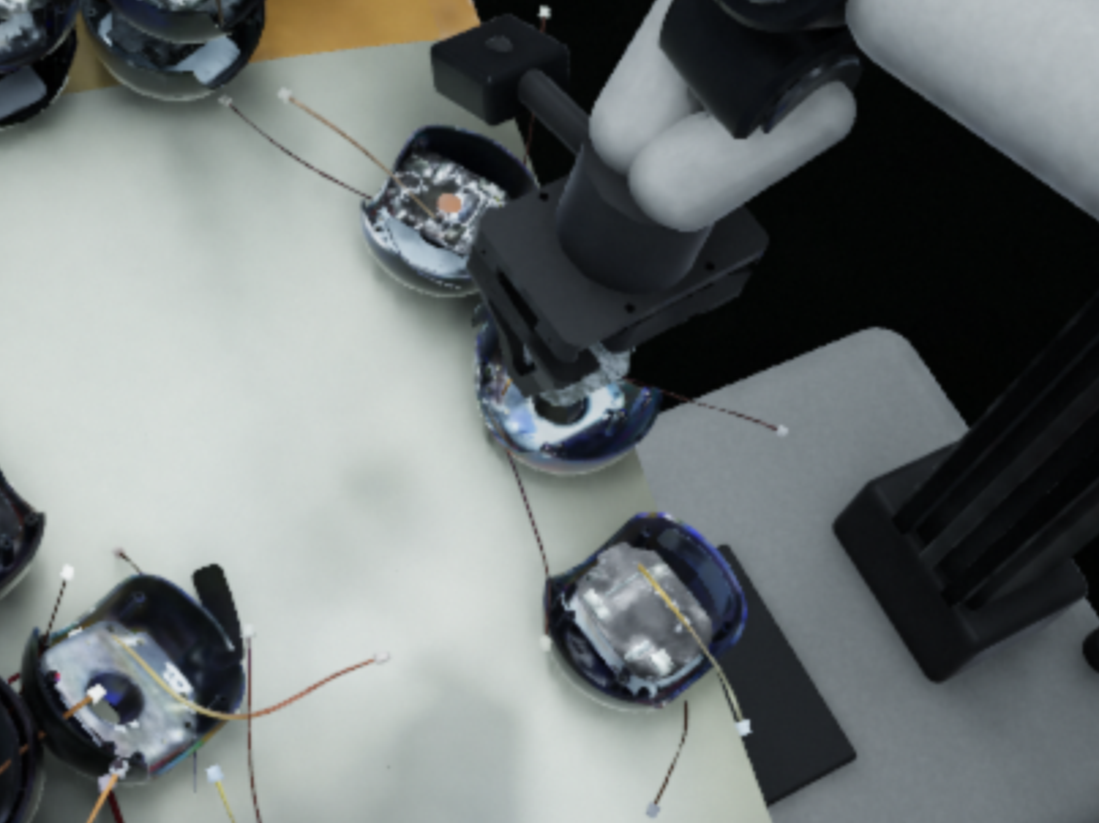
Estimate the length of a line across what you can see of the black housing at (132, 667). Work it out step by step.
Physical size: about 8.8 cm
Opposite edges: (24, 647), (245, 689)
Apparent size = sqrt((245 - 24)^2 + (689 - 647)^2) = 225 px
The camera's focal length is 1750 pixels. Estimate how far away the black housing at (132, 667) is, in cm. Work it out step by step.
Distance = focal length * physical size / apparent size = 1750 * 8.8 / 225 = 68.4 cm
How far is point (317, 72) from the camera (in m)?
0.872
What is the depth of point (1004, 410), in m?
1.210
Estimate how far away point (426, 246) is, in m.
0.813
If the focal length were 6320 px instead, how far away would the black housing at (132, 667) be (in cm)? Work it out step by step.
Distance = focal length * physical size / apparent size = 6320 * 8.8 / 225 = 247.2 cm
